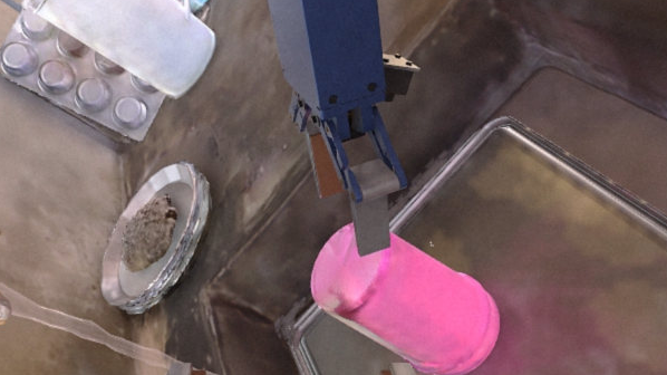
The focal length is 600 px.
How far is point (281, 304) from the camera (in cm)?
71.2
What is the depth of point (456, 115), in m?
0.613
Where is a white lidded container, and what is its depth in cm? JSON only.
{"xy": [118, 32], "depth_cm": 93.2}
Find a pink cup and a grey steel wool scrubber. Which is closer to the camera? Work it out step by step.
Pink cup: pixel (440, 318), depth ~ 45.6 cm
Grey steel wool scrubber: pixel (138, 240), depth ~ 76.2 cm
Depths: 45.6 < 76.2
Closer: pink cup
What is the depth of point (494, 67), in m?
0.592
